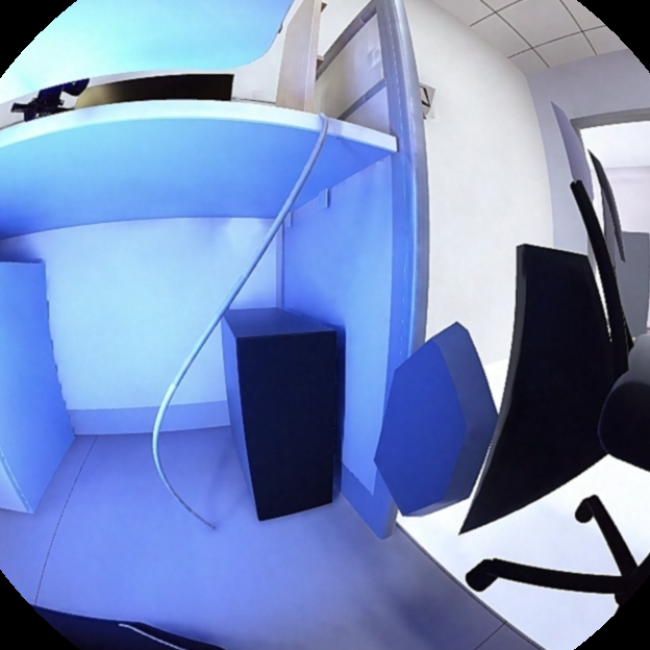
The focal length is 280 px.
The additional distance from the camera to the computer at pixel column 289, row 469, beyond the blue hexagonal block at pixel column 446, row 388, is 0.235m.
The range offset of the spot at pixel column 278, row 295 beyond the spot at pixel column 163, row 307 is 0.152m.
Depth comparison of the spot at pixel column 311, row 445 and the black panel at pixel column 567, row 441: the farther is the spot at pixel column 311, row 445.
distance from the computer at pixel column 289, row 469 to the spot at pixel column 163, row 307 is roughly 0.618m
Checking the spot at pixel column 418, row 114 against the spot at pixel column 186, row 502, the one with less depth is the spot at pixel column 418, row 114.
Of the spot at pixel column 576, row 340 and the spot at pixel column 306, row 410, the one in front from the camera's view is the spot at pixel column 576, row 340.
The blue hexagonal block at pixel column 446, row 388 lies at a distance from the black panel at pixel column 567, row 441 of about 0.200m.
